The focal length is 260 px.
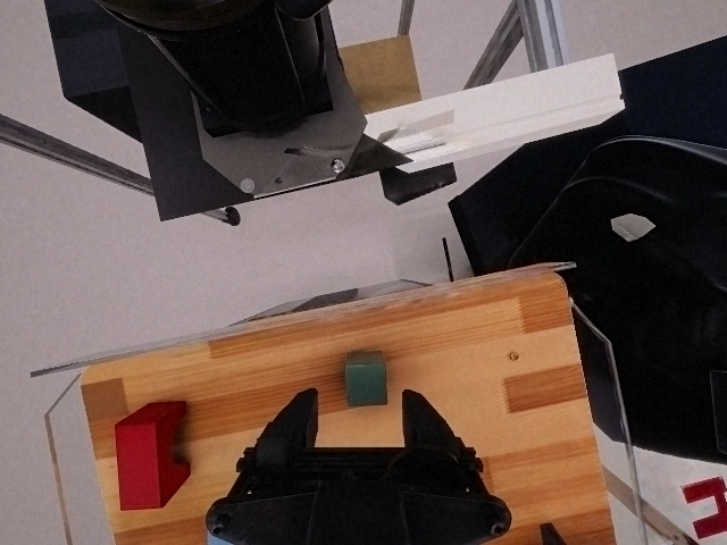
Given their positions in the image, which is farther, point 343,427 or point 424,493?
point 343,427

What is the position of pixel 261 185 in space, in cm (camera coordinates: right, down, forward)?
(-7.1, -6.1, 17.9)

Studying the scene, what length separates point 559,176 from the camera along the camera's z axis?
13.94 inches

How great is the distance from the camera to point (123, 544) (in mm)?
206

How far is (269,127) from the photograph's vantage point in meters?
0.17

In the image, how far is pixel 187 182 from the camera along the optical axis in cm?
18.2

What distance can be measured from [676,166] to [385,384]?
317 millimetres

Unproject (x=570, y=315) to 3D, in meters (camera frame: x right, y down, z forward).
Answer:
(0.167, 0.034, 0.206)

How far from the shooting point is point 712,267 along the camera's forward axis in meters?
0.21

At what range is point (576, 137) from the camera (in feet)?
1.02

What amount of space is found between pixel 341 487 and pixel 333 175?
0.552 ft

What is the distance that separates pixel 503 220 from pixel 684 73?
0.28 metres

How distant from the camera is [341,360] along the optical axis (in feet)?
0.68

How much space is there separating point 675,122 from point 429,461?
15.67 inches

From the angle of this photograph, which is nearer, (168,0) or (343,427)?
(168,0)

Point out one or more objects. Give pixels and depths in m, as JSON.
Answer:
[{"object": "red arch", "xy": [144, 449], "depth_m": 0.175}, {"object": "green block", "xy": [362, 377], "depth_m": 0.177}]

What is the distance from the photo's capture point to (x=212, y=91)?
134mm

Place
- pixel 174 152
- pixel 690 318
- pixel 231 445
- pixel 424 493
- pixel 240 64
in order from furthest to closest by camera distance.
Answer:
pixel 690 318 → pixel 231 445 → pixel 174 152 → pixel 240 64 → pixel 424 493
